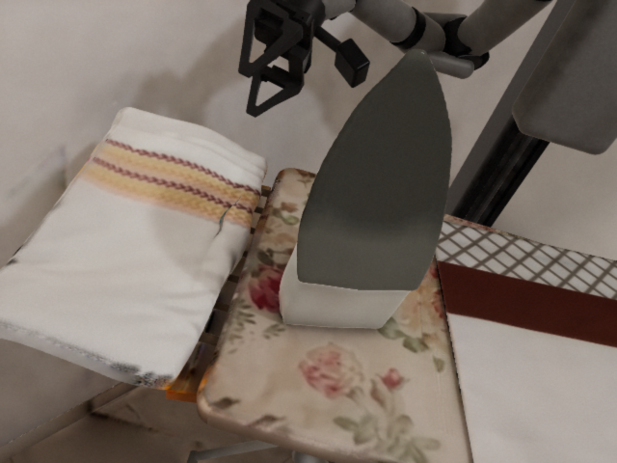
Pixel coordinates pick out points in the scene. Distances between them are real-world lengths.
Distance (the spot at pixel (70,201), the spot at pixel (375,19)) - 50.7 cm
line length the spot at pixel (85,187) to the white towel at (168,209) - 9.2 cm
deeper of the white towel at (168,209) and the spot at pixel (359,259) - the white towel at (168,209)
